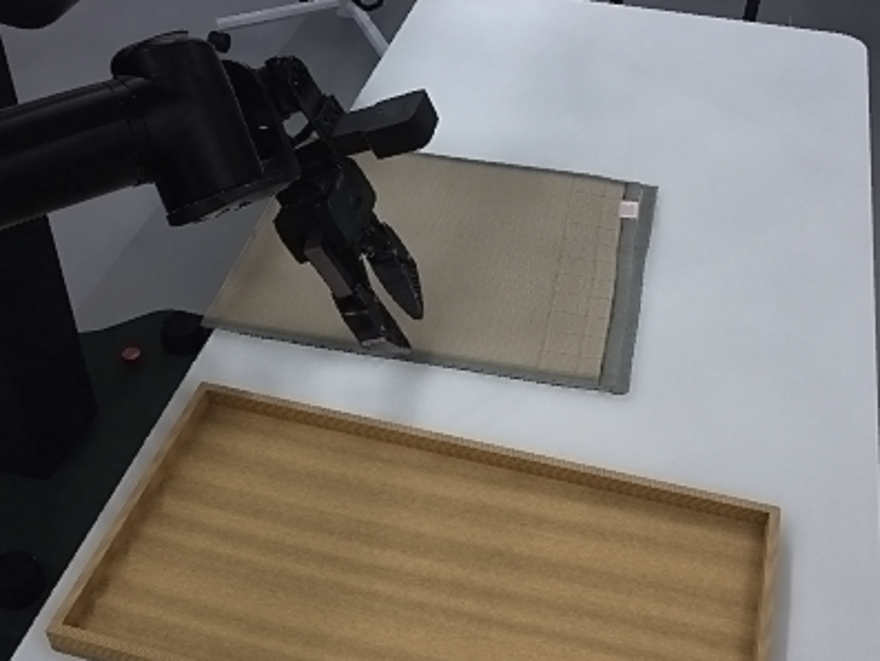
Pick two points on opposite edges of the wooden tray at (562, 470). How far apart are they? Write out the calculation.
True size ~ 47.4 cm
Endpoints: (206, 391), (769, 516)
Apparent size = sqrt((769 - 206)**2 + (516 - 391)**2) = 577 px
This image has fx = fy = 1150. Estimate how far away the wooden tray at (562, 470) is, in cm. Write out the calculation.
Distance from the camera = focal length * true size / apparent size = 1150 * 47.4 / 577 = 94.5 cm
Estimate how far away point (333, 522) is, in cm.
90.0
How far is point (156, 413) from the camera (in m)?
1.65
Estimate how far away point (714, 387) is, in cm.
103.1
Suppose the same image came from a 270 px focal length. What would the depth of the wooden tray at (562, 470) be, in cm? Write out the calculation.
Distance from the camera = focal length * true size / apparent size = 270 * 47.4 / 577 = 22.2 cm
